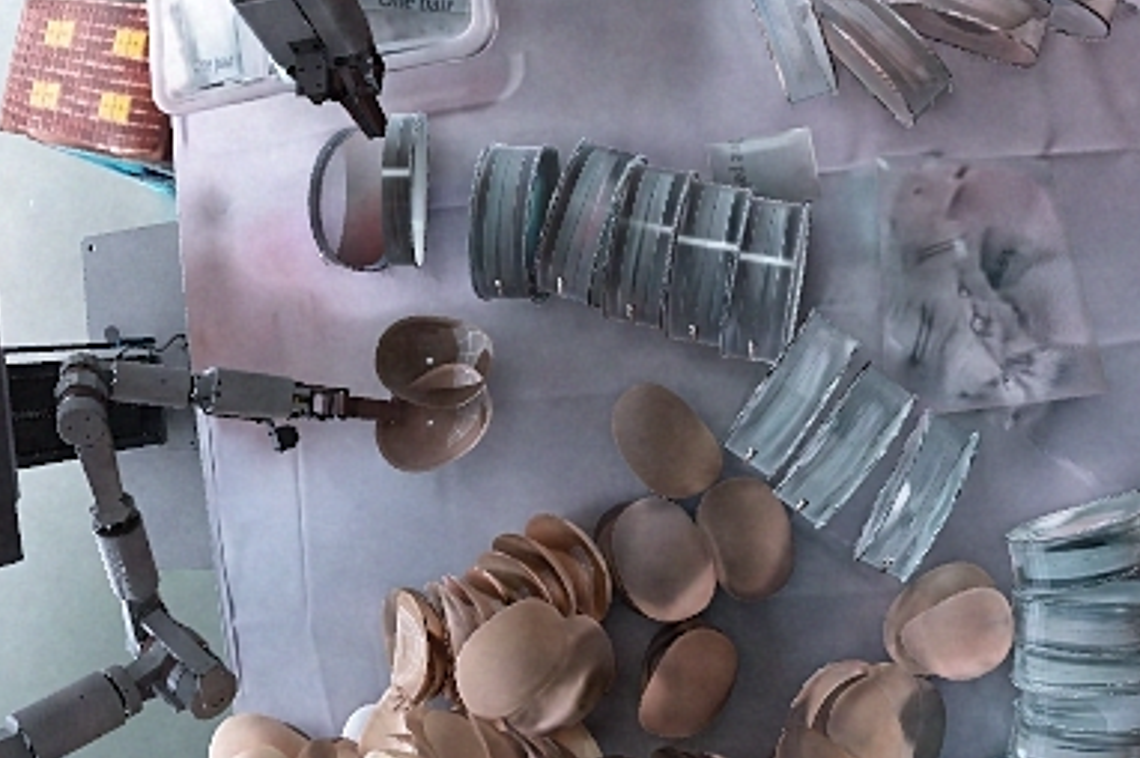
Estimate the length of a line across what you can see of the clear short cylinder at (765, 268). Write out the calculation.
True size ≈ 15.5 cm
Edge pixels: (751, 360), (776, 200)
Size in pixels = √((776 − 751)² + (360 − 200)²) = 162 px
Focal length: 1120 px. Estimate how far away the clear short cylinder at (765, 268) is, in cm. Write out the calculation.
Distance from the camera = focal length × true size / size in pixels = 1120 × 15.5 / 162 = 107.2 cm
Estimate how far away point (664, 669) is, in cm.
110.6
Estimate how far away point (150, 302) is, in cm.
172.4
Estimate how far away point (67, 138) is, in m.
1.647
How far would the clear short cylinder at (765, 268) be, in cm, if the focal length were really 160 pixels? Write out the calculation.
Distance from the camera = focal length × true size / size in pixels = 160 × 15.5 / 162 = 15.3 cm
